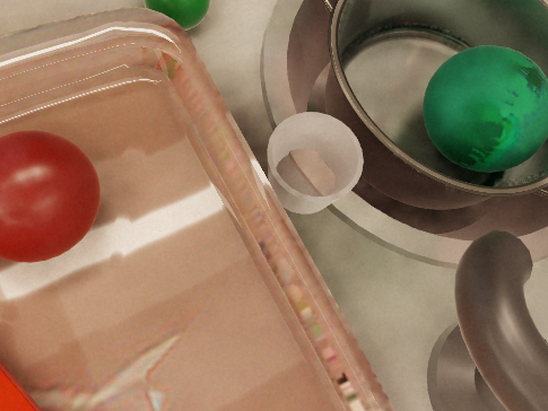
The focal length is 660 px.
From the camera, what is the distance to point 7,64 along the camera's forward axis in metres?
0.225

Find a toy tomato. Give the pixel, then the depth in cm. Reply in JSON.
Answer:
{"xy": [25, 185], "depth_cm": 18.4}

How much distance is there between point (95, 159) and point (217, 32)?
85 millimetres

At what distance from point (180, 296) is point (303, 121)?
78mm

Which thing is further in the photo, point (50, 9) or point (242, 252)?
point (50, 9)

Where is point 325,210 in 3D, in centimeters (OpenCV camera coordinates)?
(2.1, 0.1, 26.0)

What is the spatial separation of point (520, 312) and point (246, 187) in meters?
0.104

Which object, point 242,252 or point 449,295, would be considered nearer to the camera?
point 242,252

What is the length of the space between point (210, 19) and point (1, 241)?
5.46 inches

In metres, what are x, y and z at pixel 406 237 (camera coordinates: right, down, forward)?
(0.052, 0.012, 0.257)

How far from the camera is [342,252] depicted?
0.255 meters

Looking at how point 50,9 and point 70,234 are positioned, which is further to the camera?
point 50,9

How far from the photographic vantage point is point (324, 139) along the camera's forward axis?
255mm

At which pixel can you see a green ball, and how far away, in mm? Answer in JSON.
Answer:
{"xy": [490, 103], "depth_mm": 267}

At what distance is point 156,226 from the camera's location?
22.6cm

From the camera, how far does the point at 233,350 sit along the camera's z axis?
0.217 metres

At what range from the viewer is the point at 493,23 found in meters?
0.318

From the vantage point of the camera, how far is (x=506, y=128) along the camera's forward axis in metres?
0.268

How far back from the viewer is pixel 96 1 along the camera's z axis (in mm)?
275
